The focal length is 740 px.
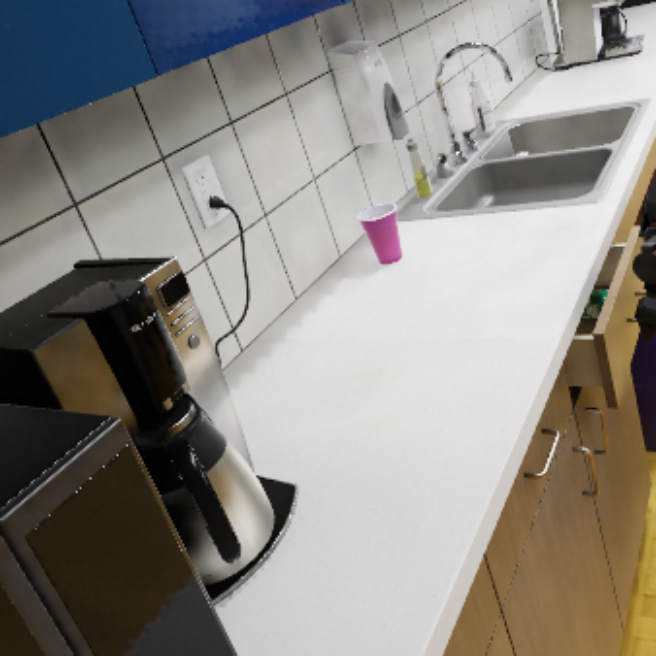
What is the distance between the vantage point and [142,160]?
4.195 feet

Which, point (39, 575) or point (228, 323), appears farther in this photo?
point (228, 323)

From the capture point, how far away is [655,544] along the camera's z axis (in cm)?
182.7

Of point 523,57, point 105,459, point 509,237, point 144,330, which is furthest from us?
point 523,57

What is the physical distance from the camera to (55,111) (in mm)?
714

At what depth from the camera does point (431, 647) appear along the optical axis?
30.59 inches

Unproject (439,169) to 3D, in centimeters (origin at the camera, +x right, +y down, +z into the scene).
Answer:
(31.9, -45.1, 205.6)

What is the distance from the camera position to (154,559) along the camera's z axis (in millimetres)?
711

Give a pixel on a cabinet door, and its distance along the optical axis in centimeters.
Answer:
(544, 604), 115.7 centimeters

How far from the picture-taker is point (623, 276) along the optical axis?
4.440ft

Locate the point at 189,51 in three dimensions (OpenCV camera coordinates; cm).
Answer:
(-16.0, -32.2, 85.4)

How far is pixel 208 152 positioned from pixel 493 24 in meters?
1.694

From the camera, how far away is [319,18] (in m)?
1.701

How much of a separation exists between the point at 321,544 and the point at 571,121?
180.0cm

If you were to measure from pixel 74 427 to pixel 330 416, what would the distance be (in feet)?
1.811

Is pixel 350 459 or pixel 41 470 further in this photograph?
pixel 350 459

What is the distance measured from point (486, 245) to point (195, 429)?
2.894 feet

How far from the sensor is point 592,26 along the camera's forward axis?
271.2 cm
